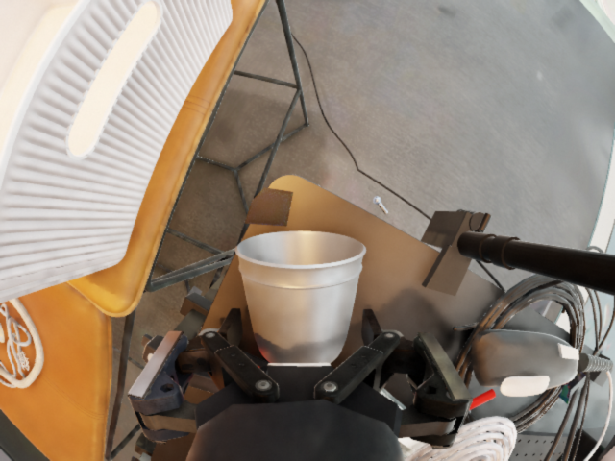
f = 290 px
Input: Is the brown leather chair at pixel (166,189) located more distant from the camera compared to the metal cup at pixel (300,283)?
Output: Yes
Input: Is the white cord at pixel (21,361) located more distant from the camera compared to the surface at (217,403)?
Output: Yes
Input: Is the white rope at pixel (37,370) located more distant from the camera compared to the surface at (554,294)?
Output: Yes
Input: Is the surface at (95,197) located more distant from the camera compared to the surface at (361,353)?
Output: Yes
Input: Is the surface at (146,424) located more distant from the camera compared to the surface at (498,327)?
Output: No
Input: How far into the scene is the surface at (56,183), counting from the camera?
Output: 10.7 cm
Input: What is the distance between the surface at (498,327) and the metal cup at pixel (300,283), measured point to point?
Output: 19.0 cm
